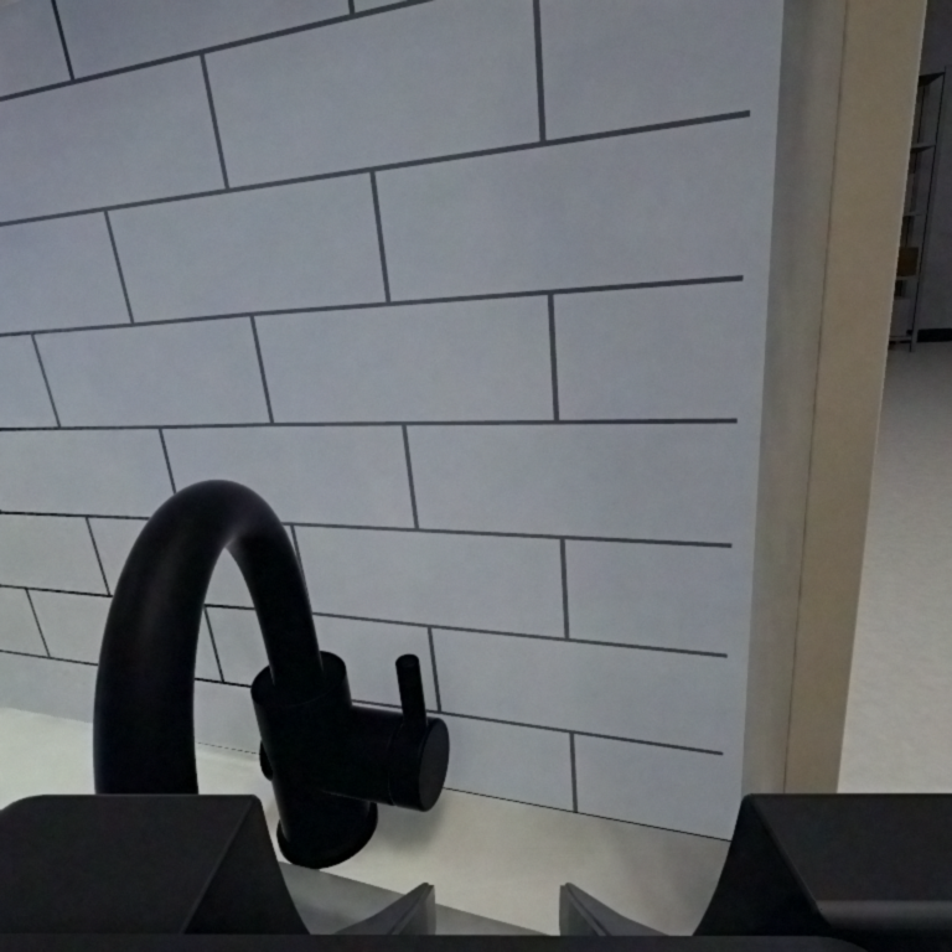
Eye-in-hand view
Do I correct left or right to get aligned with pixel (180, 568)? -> Left.
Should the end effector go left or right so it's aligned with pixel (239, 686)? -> Left.
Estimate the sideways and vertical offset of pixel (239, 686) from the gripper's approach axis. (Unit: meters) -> 0.106 meters to the left; 0.034 meters down.
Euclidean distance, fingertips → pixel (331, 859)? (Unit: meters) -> Around 0.107 meters.
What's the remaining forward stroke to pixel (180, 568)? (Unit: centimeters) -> Around 0.9 centimeters.
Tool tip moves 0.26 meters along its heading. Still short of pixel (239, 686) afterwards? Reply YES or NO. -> NO.
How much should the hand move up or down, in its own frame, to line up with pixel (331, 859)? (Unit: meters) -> 0.063 meters down.
